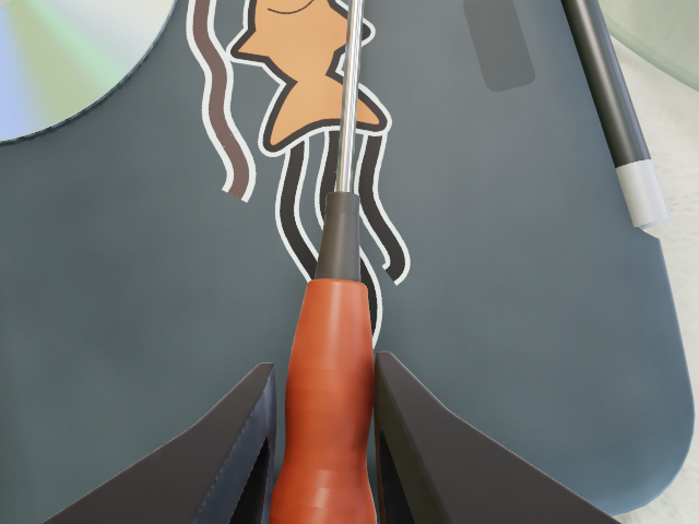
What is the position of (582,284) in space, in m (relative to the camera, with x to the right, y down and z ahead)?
(0.060, 0.006, 0.160)

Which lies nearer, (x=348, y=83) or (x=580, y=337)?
(x=348, y=83)

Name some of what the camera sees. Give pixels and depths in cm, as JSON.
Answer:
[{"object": "red handled screwdriver", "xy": [333, 319], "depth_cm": 11.7}]

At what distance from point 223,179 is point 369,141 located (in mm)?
42

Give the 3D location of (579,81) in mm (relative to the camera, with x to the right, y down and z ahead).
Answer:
(63, -50, 171)

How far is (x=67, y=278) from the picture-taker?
0.539ft

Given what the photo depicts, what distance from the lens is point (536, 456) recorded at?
0.152m

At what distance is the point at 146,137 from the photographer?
17.1 cm

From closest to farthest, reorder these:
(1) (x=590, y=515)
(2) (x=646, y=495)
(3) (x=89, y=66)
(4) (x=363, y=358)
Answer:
(1) (x=590, y=515)
(4) (x=363, y=358)
(2) (x=646, y=495)
(3) (x=89, y=66)

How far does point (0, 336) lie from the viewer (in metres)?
0.162

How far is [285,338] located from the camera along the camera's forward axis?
15.9 centimetres

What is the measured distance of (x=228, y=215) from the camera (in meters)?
0.166

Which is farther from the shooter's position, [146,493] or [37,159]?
[37,159]

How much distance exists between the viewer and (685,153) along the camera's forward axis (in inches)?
8.11

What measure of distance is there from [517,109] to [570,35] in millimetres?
28

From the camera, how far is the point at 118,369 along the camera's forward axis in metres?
0.159

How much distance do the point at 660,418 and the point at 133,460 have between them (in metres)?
0.133

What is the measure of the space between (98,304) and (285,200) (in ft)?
0.188
